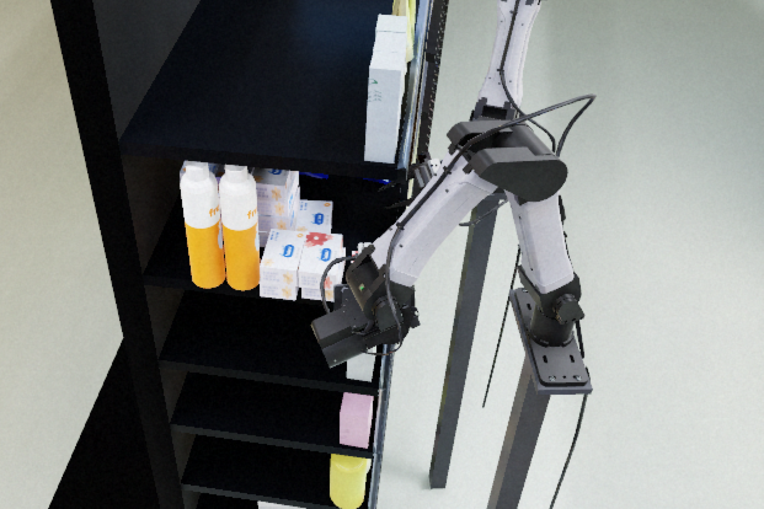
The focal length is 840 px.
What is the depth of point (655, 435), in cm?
251.5
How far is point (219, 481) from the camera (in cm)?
186.4
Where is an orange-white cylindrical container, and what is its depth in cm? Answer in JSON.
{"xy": [208, 242], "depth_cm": 134.9}
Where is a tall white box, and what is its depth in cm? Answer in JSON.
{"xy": [399, 39], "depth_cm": 116.8}
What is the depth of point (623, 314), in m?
2.889
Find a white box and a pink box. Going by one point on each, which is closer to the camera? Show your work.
White box: pixel (390, 91), depth: about 112.9 cm
Pink box: pixel (357, 419), depth: about 161.4 cm
Compare the depths: 112.9 < 161.4
Closer: white box
